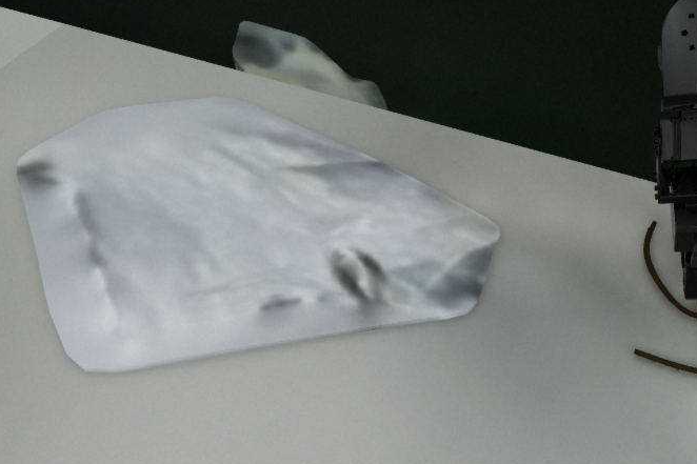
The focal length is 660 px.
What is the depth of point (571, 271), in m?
0.897
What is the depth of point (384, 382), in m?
0.814
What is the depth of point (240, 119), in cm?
112.5
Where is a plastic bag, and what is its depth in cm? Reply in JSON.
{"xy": [174, 195], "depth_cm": 101.8}
